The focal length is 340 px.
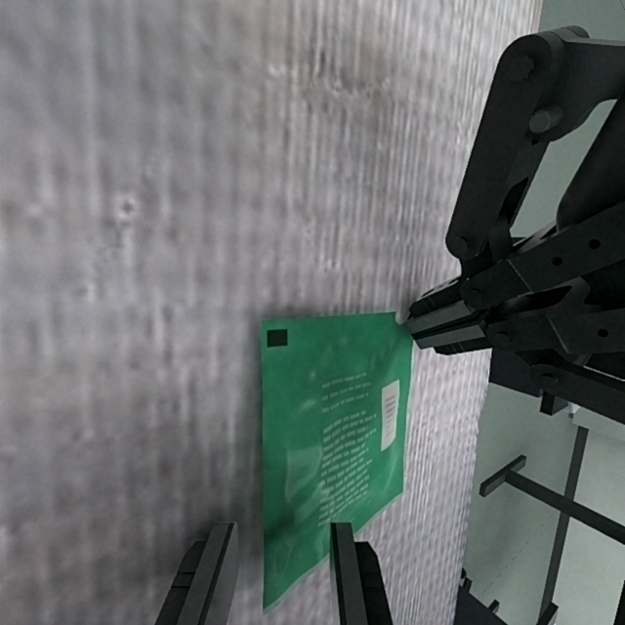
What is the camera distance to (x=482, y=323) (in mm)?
126

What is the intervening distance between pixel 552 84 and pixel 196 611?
0.154 m

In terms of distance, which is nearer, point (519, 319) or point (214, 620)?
point (214, 620)

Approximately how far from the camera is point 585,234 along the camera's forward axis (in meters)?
0.082

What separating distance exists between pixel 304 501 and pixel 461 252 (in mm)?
104

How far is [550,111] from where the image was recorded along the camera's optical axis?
81 millimetres

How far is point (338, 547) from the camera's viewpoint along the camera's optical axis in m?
0.102

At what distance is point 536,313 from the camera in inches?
4.18

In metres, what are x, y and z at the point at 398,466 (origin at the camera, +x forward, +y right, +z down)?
(0.174, 0.044, 0.078)

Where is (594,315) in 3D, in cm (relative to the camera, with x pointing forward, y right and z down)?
(8.9, 7.3, 0.1)

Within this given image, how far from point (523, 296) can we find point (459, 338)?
27 millimetres

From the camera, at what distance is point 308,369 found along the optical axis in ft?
0.395

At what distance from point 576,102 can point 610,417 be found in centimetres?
8.9

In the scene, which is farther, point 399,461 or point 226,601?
point 399,461

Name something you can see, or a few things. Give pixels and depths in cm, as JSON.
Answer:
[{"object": "green packet", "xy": [315, 430], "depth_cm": 12.2}]

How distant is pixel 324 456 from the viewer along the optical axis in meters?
0.126

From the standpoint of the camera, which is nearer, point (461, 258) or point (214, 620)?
point (214, 620)

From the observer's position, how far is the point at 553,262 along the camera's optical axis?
0.297 feet
